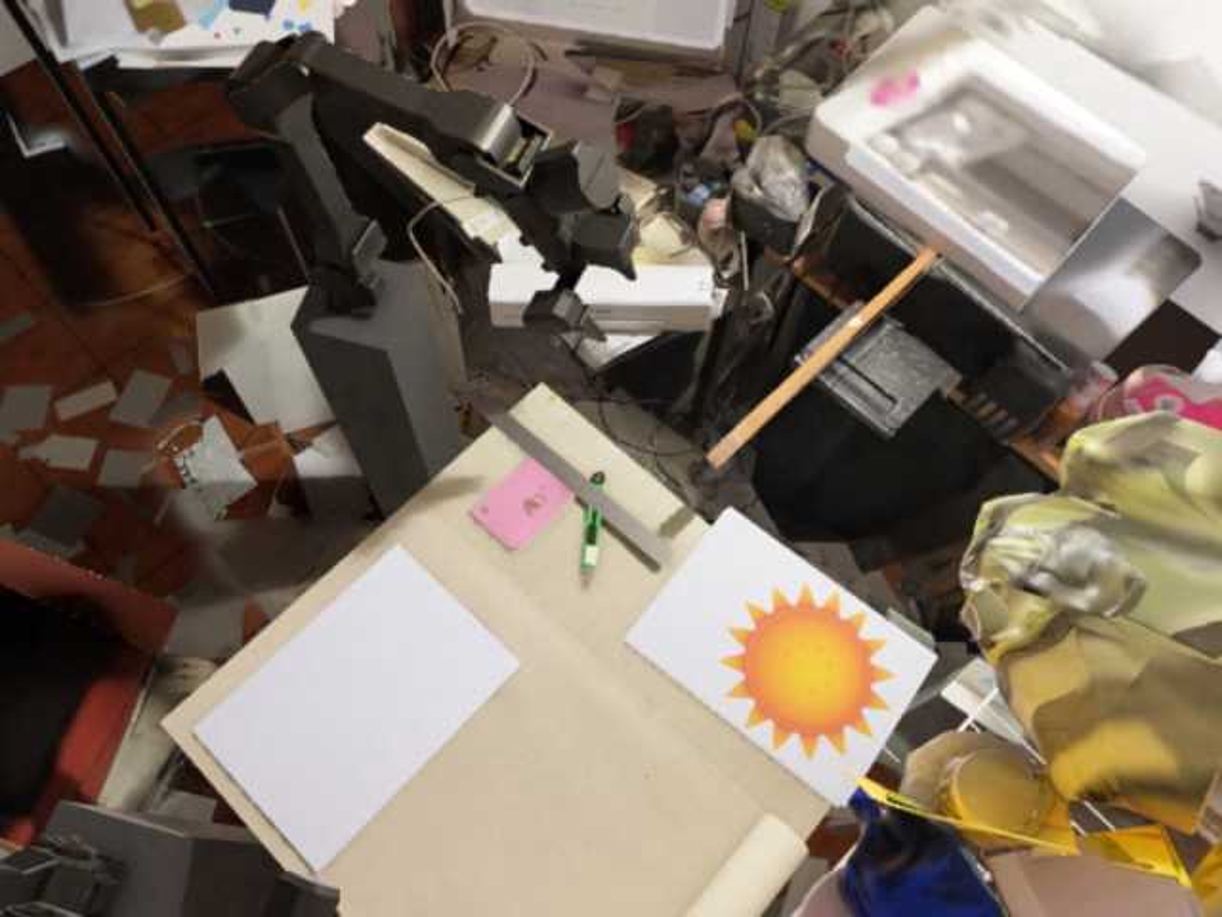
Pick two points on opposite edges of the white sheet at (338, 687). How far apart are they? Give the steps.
Actual size ≈ 21.4 cm
Edge pixels: (291, 640), (419, 768)
Apparent size = √((419 − 291)² + (768 − 640)²) = 181 px
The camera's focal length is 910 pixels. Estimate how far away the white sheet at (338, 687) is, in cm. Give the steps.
Depth = focal length × actual size ÷ apparent size = 910 × 21.4 ÷ 181 = 107.6 cm
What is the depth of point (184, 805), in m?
1.733
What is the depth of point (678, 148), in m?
1.510
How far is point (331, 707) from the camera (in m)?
1.033
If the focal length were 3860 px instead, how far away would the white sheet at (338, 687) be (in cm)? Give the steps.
Depth = focal length × actual size ÷ apparent size = 3860 × 21.4 ÷ 181 = 456.4 cm
